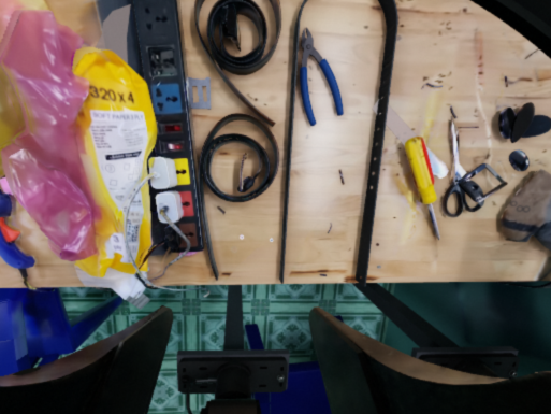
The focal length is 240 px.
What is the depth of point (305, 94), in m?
0.361
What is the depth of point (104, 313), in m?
0.881
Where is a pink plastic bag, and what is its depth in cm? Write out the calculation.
Position in the image: (55, 155)
Endpoints: (38, 9), (53, 253)
Size in pixels = sqrt((53 - 38)^2 + (253 - 9)^2) = 244 px
True size ≈ 27.8 cm
Distance from the camera = focal length * true size / size in pixels = 240 * 27.8 / 244 = 27.3 cm
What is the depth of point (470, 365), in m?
0.453
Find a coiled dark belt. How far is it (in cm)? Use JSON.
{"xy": [248, 62], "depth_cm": 33.9}
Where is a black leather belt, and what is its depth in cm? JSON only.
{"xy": [367, 226], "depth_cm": 40.3}
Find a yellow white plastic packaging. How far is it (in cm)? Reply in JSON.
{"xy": [111, 159], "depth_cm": 26.5}
